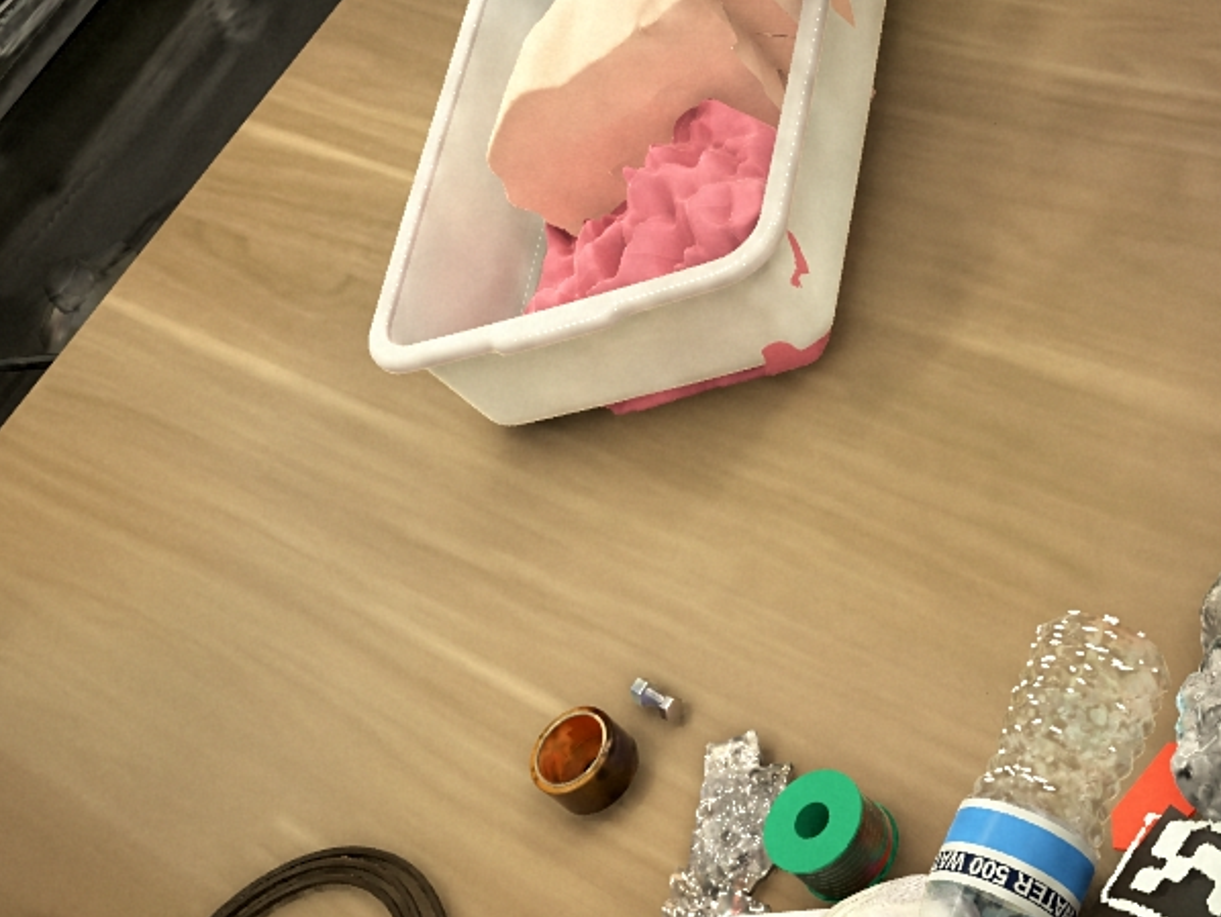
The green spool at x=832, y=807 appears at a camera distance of 106.0 cm.
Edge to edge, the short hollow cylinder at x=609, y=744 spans 5.2 cm.
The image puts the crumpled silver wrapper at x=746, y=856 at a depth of 110.9 cm.
